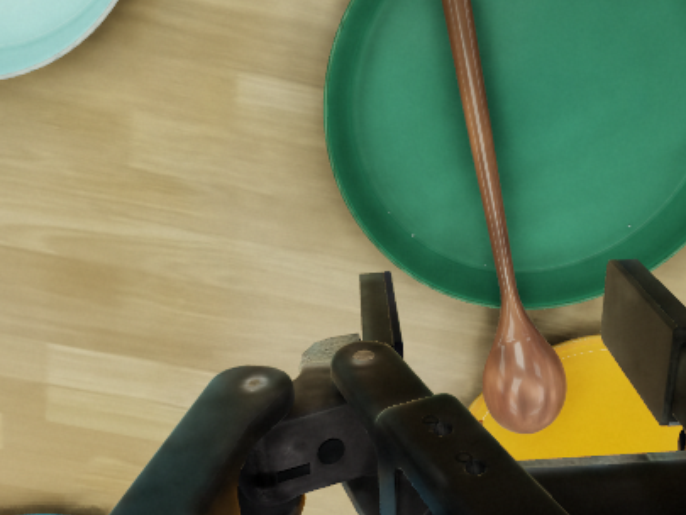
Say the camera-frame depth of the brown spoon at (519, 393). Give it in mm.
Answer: 339
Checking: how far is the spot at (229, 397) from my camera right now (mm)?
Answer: 112
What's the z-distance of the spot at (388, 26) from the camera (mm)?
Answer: 307
